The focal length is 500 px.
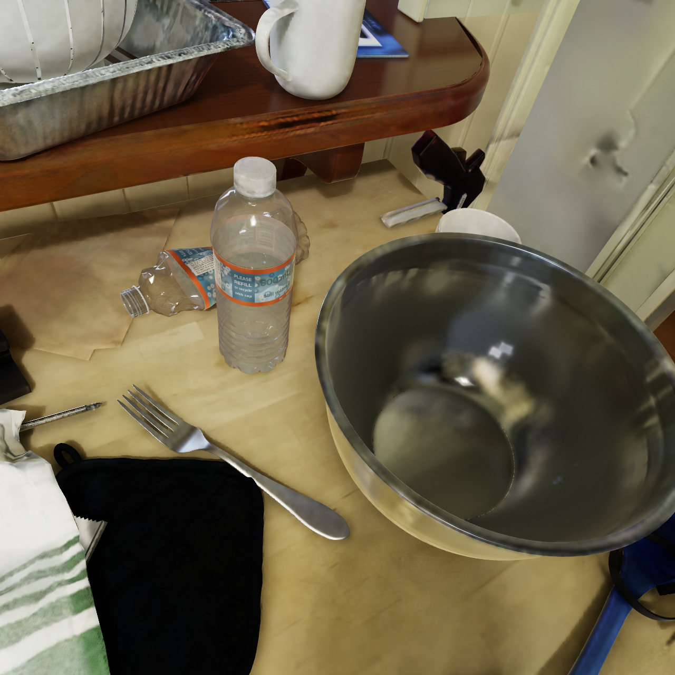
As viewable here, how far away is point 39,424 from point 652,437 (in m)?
0.456

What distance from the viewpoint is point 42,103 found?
1.109 feet

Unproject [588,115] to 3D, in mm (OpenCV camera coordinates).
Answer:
(845, -746, 1677)

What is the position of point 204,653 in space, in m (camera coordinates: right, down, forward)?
(-0.084, 0.199, 0.314)

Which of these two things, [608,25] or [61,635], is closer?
[61,635]

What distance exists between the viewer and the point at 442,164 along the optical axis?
1.934ft

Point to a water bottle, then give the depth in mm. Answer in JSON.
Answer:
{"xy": [249, 257], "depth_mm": 346}

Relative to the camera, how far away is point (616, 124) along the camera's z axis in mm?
1608

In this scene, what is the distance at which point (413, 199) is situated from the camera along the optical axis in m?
0.675

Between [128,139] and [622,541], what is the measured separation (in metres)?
0.437

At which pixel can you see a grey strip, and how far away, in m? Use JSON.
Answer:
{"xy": [391, 220], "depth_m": 0.629}

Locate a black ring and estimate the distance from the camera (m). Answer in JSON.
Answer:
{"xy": [623, 591], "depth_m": 0.366}

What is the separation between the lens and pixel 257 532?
365mm

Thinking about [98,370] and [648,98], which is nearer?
[98,370]

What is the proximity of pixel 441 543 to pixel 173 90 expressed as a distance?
0.407 m

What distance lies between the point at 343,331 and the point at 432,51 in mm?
403

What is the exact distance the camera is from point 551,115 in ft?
5.875

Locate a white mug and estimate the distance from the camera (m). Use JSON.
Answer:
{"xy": [320, 47], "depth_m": 0.429}

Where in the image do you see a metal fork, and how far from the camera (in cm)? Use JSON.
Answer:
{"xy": [312, 516], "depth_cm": 38.5}

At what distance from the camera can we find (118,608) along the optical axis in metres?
0.322

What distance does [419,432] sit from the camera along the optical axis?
1.463 ft

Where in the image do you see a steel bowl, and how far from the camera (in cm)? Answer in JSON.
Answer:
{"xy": [469, 370], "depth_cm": 48.1}

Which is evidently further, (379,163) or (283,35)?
(379,163)
